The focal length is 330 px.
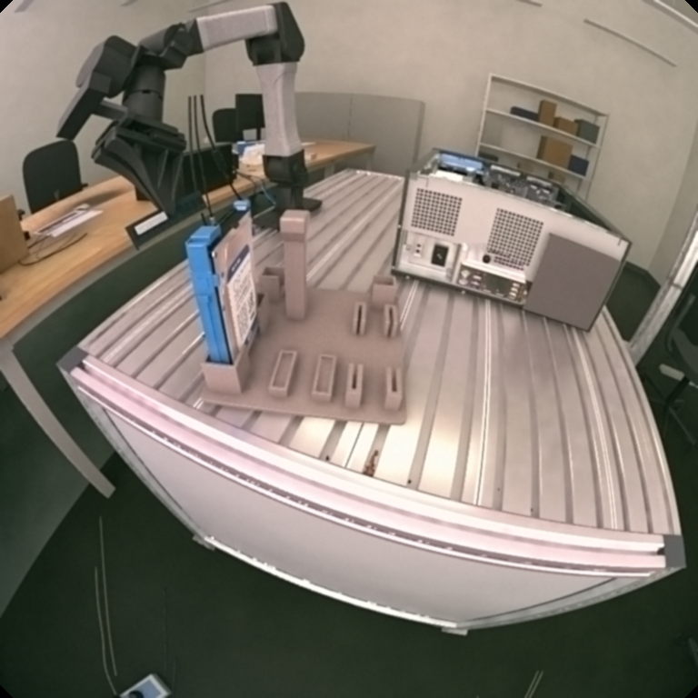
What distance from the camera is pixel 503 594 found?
1.183 ft

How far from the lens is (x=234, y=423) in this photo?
30.0 cm

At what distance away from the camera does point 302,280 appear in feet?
1.241

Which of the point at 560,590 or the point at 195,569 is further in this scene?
the point at 195,569

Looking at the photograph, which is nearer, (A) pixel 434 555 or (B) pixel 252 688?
(A) pixel 434 555

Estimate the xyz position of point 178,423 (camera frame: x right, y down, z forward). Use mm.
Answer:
(-174, 77, 305)

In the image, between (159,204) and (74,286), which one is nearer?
(159,204)

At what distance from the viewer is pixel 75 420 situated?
1119 mm

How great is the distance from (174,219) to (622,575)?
0.637m

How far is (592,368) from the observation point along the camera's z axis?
1.305ft

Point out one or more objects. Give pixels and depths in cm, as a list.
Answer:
- disk [236, 287]: 29.4 cm
- open computer case [526, 264]: 44.4 cm

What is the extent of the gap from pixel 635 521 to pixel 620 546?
0.111ft

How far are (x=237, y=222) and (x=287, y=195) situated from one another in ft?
1.445

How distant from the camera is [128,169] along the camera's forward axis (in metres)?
0.280

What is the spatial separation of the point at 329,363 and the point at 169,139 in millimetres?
319

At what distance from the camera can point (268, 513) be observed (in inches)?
14.82

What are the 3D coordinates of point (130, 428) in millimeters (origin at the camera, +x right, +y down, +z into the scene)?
(-304, 111, 387)

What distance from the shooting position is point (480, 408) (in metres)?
0.335
